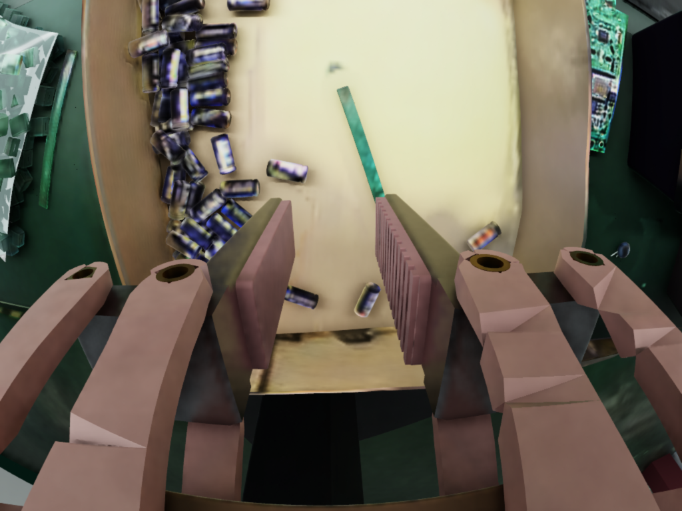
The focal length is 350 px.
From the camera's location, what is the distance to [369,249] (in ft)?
0.574

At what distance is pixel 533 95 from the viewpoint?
0.439ft

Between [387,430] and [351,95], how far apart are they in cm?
83.7

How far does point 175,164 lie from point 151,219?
3.0cm

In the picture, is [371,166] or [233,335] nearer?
[233,335]

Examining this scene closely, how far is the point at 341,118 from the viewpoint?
0.149m

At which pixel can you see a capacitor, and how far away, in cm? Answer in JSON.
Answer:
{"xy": [286, 169], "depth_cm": 15.0}

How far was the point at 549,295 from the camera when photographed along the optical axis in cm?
4.5

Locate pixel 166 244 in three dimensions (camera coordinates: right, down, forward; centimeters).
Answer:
(-9.0, -0.6, 16.2)

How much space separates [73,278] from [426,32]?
161 mm

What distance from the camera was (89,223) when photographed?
16.7cm

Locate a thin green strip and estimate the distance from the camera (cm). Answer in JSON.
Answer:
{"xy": [358, 141], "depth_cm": 15.1}

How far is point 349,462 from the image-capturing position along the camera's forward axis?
466 mm

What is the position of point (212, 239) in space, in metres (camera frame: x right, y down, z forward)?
(-0.062, -0.008, 0.159)

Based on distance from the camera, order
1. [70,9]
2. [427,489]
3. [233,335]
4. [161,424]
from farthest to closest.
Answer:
[427,489], [70,9], [233,335], [161,424]

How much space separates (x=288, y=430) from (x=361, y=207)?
1.427 feet

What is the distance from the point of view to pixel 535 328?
3.2 centimetres

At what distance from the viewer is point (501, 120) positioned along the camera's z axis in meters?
0.149

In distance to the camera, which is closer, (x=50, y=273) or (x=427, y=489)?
(x=50, y=273)
